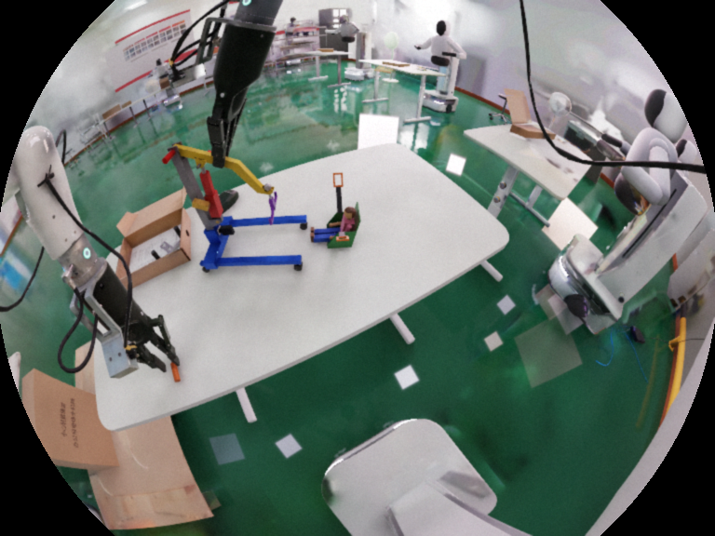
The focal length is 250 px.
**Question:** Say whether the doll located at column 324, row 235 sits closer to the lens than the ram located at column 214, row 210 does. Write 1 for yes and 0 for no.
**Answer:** 0

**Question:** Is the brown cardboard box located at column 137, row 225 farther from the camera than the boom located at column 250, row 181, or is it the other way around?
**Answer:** the brown cardboard box

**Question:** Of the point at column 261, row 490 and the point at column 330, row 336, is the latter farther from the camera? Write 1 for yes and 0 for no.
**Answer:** 0

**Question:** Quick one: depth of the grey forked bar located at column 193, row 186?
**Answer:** 39.4 centimeters

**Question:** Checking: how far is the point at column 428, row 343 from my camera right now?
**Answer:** 119.3 centimeters

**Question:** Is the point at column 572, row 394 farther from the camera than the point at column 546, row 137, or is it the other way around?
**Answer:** the point at column 572, row 394

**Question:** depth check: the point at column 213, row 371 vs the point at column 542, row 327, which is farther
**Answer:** the point at column 542, row 327

